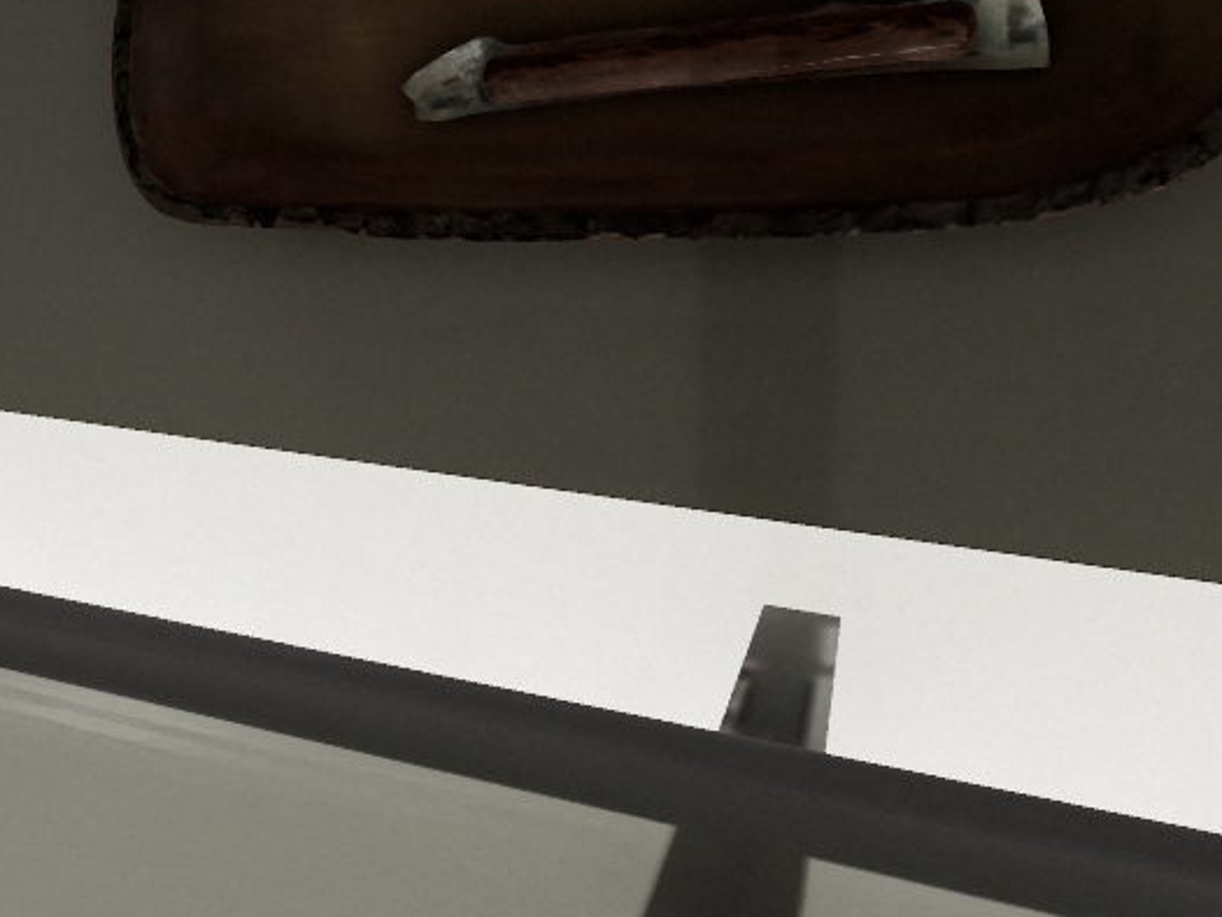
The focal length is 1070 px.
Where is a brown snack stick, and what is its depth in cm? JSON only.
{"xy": [466, 75], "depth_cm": 46.6}
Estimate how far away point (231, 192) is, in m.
0.495
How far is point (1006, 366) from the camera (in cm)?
43.4
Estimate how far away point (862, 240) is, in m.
0.446
